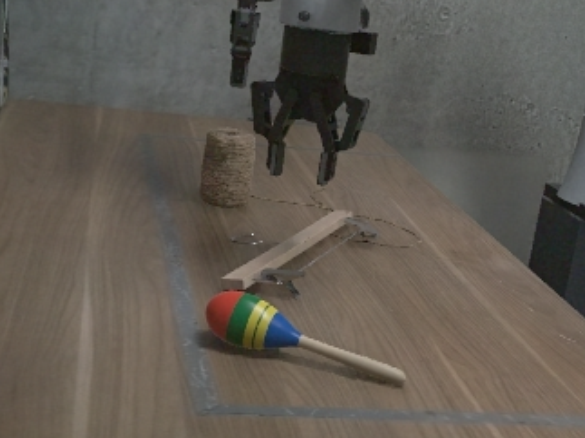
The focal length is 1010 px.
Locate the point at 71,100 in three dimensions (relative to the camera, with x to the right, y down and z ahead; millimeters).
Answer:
(-429, -231, 1987)

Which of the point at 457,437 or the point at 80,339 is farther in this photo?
the point at 80,339

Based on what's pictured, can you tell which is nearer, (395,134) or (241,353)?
(241,353)

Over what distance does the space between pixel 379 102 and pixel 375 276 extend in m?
0.94

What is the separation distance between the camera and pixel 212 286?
43.34 inches

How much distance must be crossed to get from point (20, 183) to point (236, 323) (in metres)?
0.58

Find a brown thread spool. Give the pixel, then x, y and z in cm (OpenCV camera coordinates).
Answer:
(236,149), at (-7.5, -9.4, 136.9)

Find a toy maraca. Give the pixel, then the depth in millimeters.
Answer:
(229, 319), 931 millimeters

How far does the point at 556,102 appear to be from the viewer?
2.15 metres

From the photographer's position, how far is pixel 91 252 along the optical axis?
1.16 m

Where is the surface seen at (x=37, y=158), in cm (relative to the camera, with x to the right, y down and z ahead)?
(-38.3, -9.1, 153.7)

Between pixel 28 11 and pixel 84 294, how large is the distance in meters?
1.04

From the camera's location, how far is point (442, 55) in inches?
81.93

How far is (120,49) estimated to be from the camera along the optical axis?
1.97m

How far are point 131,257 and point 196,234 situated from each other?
133 millimetres

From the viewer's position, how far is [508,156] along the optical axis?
7.133 ft

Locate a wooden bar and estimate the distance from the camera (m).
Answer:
(285, 250), 1.191 m

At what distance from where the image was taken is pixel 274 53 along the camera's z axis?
6.638 ft

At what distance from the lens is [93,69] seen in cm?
197.6

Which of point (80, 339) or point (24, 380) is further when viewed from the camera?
point (80, 339)
